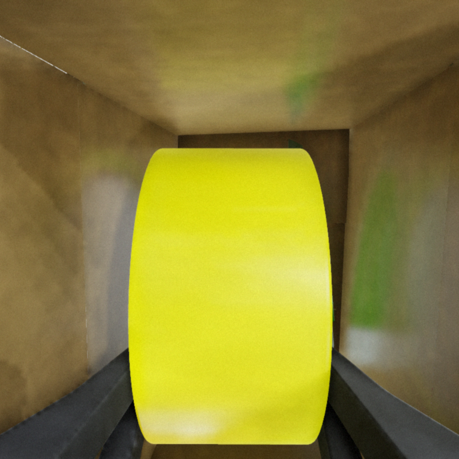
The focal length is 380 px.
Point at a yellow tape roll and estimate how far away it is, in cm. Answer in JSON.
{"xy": [255, 306], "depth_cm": 8.5}
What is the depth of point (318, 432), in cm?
9.7
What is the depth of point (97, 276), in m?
0.10
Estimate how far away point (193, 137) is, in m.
0.19
